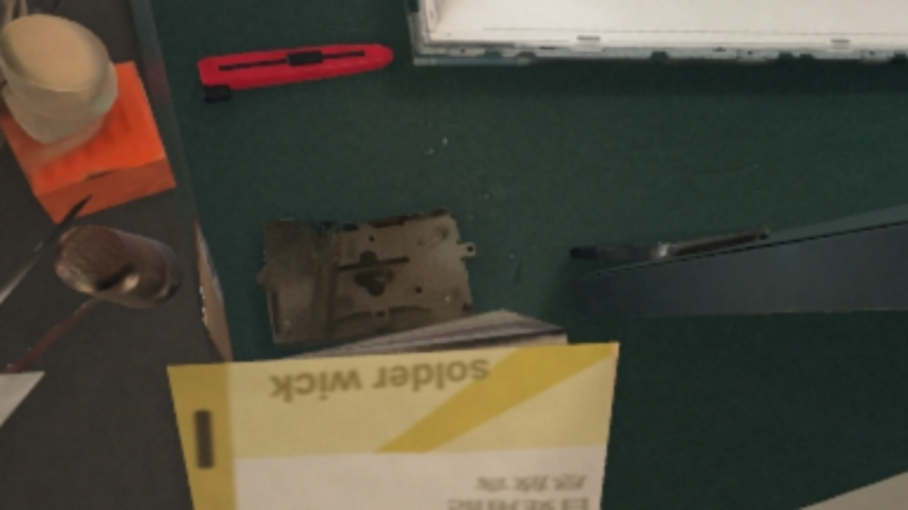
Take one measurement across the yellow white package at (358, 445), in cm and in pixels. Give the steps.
Real span ≈ 20.8 cm
Opposite edges: (183, 455), (608, 432)
Apparent span = √((608 - 183)² + (455 - 432)²) = 426 px
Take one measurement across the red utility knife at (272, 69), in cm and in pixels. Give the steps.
Real span ≈ 13.1 cm
Opposite edges: (202, 81), (390, 50)
Apparent span = √((390 - 202)² + (81 - 50)²) = 191 px
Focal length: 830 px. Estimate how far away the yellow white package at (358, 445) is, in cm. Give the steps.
Depth = focal length · real span / apparent span = 830 · 20.8 / 426 = 40.5 cm
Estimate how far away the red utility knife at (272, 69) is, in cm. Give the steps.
Depth = focal length · real span / apparent span = 830 · 13.1 / 191 = 56.9 cm
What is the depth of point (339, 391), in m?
0.398
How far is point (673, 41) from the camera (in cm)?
60.8
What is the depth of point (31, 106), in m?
0.338
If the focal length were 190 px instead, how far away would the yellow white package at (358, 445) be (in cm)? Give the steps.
Depth = focal length · real span / apparent span = 190 · 20.8 / 426 = 9.3 cm
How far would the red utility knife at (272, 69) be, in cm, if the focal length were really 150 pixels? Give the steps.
Depth = focal length · real span / apparent span = 150 · 13.1 / 191 = 10.3 cm
